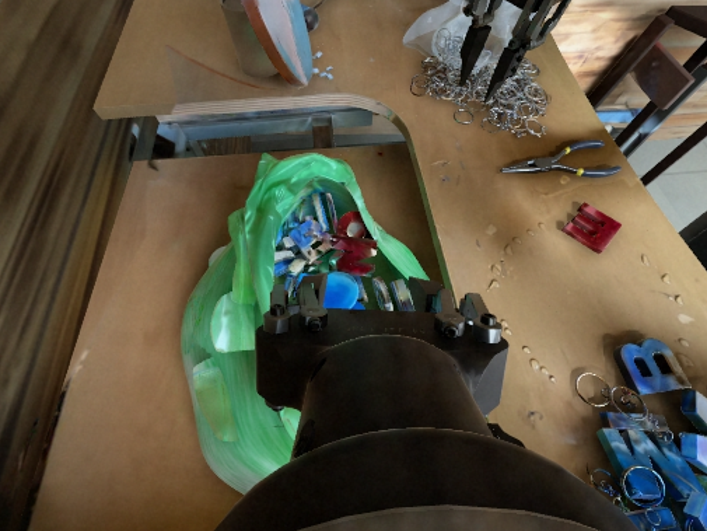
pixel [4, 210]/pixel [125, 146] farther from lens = pixel [125, 146]
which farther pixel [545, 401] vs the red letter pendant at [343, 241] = red letter pendant at [343, 241]
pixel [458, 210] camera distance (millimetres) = 333
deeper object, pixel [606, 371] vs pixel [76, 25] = pixel [76, 25]
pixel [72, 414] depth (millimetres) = 308
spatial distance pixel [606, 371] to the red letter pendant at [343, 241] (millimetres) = 248
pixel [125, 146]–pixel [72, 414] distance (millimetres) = 403
